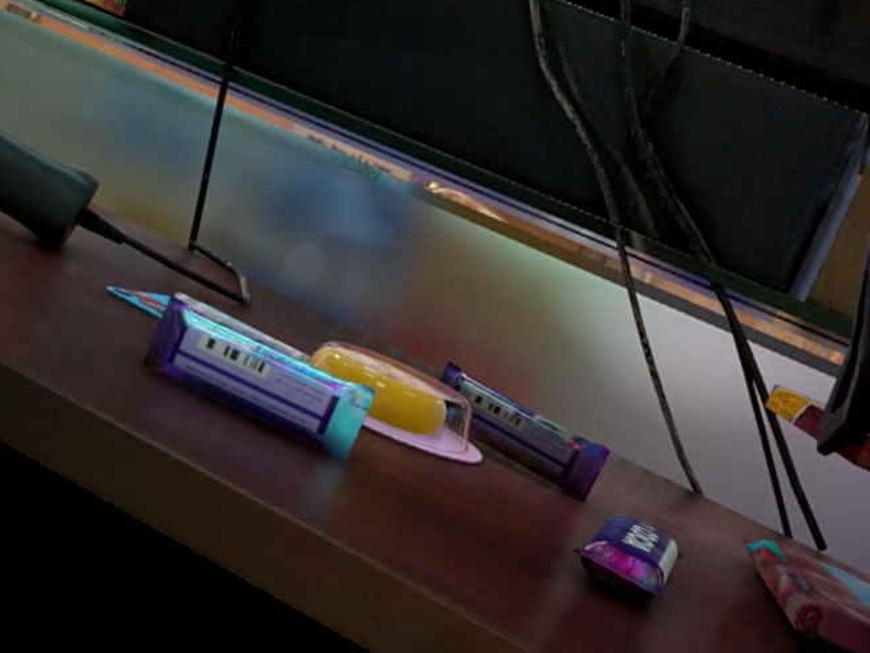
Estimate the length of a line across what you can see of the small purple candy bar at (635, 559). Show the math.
Actual size ~ 2.5 cm
Opposite edges: (592, 537), (667, 575)
Size in the image = sqrt((667 - 592)**2 + (575 - 537)**2) = 84 px
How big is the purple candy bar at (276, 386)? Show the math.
Actual size ~ 7.2 cm
Opposite edges: (155, 330), (360, 425)
Size in the image = sqrt((360 - 155)**2 + (425 - 330)**2) = 226 px
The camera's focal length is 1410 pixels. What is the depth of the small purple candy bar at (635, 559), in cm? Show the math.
Depth = focal length * actual size / size in the image = 1410 * 2.5 / 84 = 42.0 cm
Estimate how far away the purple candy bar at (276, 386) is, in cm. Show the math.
Depth = focal length * actual size / size in the image = 1410 * 7.2 / 226 = 44.9 cm
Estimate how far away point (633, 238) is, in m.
0.714
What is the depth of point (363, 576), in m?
0.340
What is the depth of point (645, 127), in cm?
72.5
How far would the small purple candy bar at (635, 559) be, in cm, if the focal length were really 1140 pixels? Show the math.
Depth = focal length * actual size / size in the image = 1140 * 2.5 / 84 = 33.9 cm
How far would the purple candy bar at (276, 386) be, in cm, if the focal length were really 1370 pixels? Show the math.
Depth = focal length * actual size / size in the image = 1370 * 7.2 / 226 = 43.6 cm
